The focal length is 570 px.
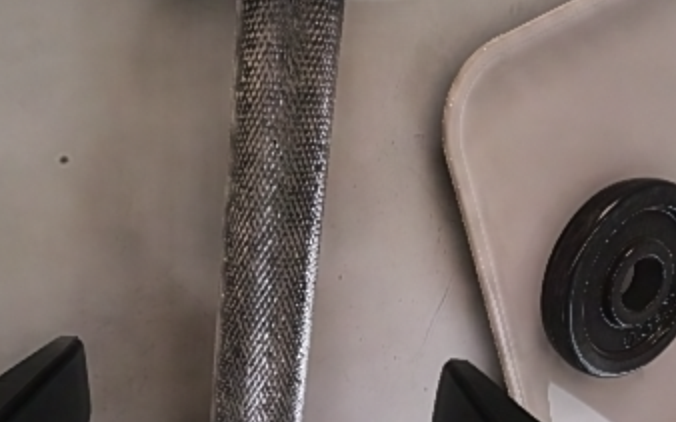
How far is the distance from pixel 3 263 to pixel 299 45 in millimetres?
107

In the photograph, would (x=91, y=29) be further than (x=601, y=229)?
No

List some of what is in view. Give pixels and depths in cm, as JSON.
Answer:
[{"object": "silver dumbbell bar", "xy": [257, 401], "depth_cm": 13.9}]

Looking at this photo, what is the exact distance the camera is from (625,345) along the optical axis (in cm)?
27.7

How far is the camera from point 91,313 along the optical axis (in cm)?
17.2

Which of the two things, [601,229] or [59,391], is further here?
[601,229]

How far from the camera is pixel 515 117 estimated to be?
0.231 m

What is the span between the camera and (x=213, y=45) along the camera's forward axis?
6.91 inches

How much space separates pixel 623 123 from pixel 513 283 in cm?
8.4

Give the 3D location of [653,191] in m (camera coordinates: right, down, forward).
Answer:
(0.132, -0.007, 0.256)

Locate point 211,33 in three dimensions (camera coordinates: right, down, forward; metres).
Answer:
(-0.040, -0.053, 0.174)

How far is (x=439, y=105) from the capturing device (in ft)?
0.719

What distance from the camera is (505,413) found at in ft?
0.335

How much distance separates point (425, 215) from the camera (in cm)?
22.6

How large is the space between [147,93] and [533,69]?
0.145 metres

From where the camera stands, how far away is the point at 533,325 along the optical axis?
0.261 meters

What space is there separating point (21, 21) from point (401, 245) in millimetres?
146
